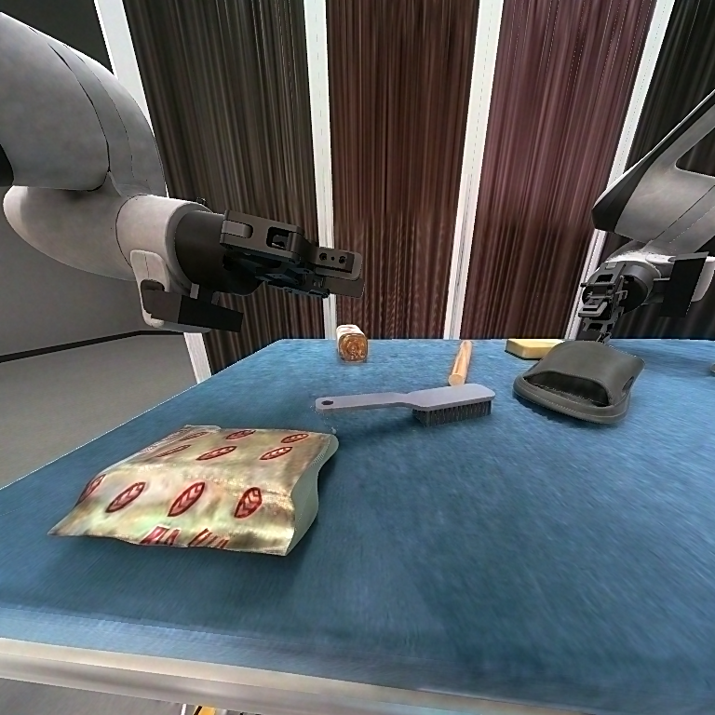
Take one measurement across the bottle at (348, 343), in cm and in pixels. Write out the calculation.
Actual size ≈ 6.3 cm
Edges: (337, 343), (367, 343)
Size in the image = 367 - 337 = 30 px
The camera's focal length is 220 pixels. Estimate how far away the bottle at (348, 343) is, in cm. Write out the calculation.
Distance = focal length × actual size / size in the image = 220 × 6.3 / 30 = 46.2 cm
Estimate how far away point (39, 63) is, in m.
0.143
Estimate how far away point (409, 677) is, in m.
0.097
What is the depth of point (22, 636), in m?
0.116
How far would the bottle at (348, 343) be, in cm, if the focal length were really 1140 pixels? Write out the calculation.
Distance = focal length × actual size / size in the image = 1140 × 6.3 / 30 = 239.4 cm
